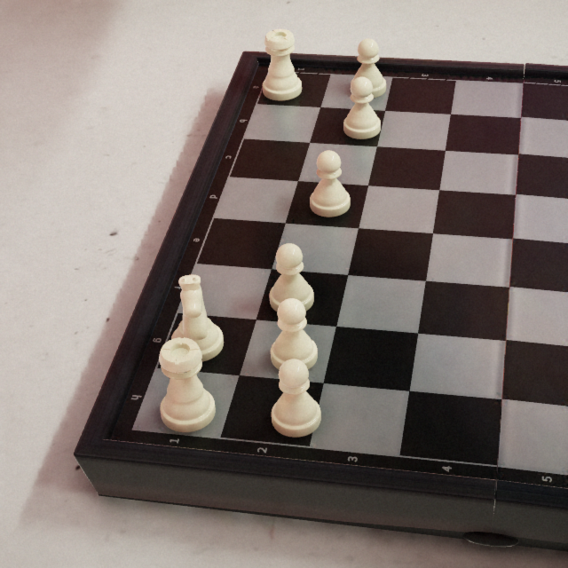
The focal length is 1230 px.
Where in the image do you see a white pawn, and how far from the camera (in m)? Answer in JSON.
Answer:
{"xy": [329, 191], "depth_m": 0.452}

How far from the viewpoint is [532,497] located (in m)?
0.345

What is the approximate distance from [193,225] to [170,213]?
44 millimetres

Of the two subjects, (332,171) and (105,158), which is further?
(105,158)

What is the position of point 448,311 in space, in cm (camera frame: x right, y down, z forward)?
(5.5, 0.9, 41.2)

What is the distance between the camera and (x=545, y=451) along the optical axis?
14.23 inches

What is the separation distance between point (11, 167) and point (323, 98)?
136 millimetres

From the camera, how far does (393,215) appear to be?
17.90 inches

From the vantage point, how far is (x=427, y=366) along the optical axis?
39.1cm

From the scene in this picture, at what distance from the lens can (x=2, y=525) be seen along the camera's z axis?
376 millimetres

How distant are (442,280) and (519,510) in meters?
0.101

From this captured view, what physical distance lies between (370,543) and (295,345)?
6.6 centimetres

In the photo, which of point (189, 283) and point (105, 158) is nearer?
point (189, 283)

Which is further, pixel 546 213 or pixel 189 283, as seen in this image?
pixel 546 213

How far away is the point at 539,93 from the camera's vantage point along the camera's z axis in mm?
515

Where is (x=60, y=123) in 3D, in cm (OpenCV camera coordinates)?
(-10.0, -7.2, 55.2)

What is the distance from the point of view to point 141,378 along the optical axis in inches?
15.50

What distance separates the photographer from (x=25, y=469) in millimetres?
393
